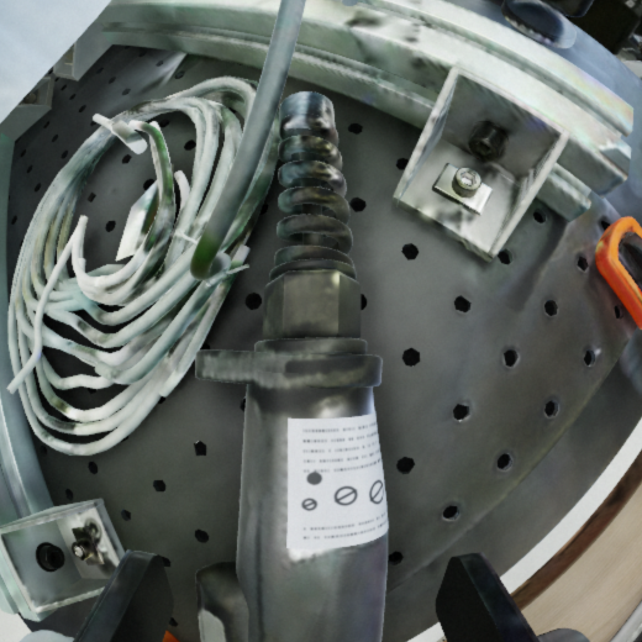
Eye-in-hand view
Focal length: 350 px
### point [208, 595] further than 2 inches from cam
Yes.

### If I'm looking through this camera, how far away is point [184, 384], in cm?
Somewhere near 11.8 centimetres.

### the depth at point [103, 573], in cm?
10.3 centimetres or so.

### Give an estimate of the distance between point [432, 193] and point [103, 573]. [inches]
approx 8.0 inches

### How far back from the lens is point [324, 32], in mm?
Estimated at 92 millimetres.

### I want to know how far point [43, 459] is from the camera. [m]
0.121 metres from the camera.

